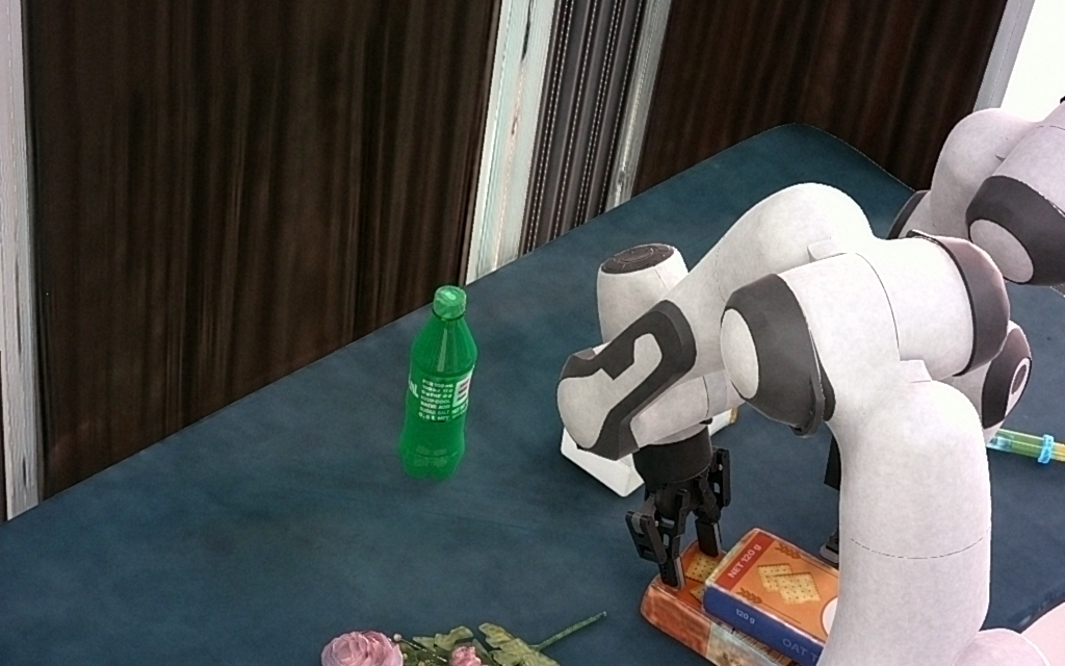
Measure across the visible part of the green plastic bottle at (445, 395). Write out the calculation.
True size ≈ 6.0 cm
Edge pixels: (407, 390), (467, 398)
Apparent size = √((467 − 407)² + (398 − 390)²) = 61 px
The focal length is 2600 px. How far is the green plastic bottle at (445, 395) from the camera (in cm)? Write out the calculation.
Depth = focal length × true size ÷ apparent size = 2600 × 6.0 ÷ 61 = 255.7 cm
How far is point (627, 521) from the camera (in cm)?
242.9
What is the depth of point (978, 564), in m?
1.89
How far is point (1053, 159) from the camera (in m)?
2.17
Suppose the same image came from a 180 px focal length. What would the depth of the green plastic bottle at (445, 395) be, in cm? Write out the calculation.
Depth = focal length × true size ÷ apparent size = 180 × 6.0 ÷ 61 = 17.7 cm
